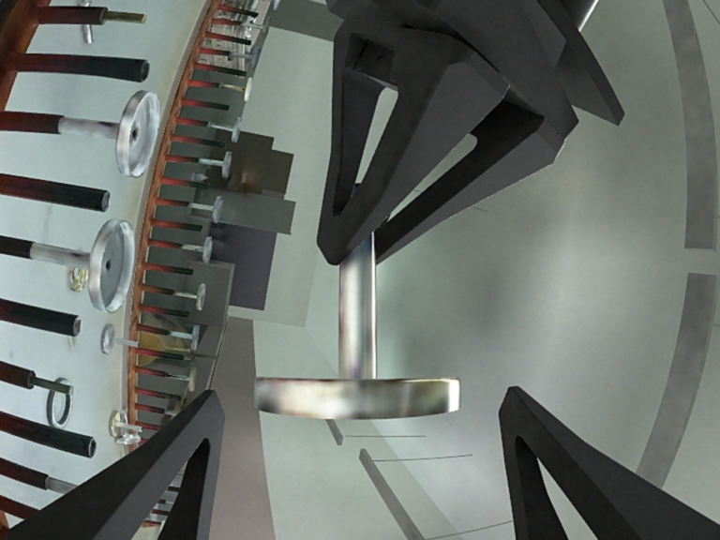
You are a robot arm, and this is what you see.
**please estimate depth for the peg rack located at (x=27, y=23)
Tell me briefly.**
Depth: 0.173 m.

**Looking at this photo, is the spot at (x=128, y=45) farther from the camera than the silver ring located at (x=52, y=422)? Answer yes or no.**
Yes

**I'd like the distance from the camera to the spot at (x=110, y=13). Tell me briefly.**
Its depth is about 0.198 m.

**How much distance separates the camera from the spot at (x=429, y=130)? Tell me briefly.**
0.080 m or so.

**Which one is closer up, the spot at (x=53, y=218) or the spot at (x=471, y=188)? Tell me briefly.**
the spot at (x=471, y=188)

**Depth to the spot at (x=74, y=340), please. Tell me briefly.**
Roughly 0.475 m.

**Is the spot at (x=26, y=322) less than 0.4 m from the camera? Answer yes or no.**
Yes

